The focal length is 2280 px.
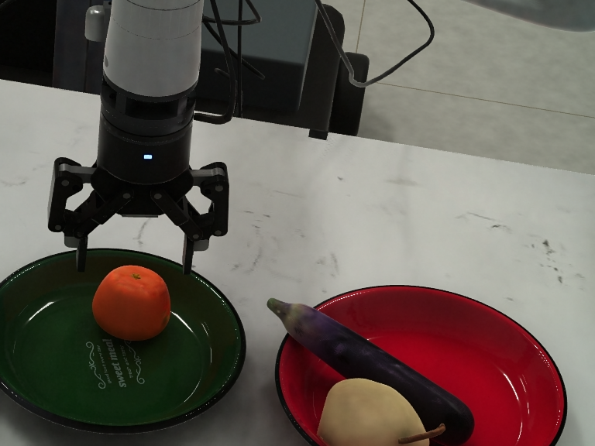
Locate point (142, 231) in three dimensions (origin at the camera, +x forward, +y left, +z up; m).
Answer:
(2.060, 0.140, -0.007)

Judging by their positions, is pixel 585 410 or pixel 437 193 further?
pixel 437 193

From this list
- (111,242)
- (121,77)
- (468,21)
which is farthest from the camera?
(468,21)

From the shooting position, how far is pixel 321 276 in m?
2.041

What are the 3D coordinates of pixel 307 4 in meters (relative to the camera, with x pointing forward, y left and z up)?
(2.960, -0.014, 0.284)

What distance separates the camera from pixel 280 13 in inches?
115.60

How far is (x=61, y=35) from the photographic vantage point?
8.732 feet

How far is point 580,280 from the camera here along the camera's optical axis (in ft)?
6.814

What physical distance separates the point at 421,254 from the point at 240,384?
0.250 metres

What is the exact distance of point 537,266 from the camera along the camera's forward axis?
6.841 feet

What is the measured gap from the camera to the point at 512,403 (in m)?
1.933

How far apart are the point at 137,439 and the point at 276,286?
0.233 metres

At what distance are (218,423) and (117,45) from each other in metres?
0.339

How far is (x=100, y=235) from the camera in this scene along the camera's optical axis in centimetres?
204.8

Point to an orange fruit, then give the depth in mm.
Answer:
[142, 295], 1910 mm

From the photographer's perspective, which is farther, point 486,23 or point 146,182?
point 486,23

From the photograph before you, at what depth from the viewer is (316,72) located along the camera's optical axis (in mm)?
2983

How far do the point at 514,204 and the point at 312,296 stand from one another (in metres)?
0.247
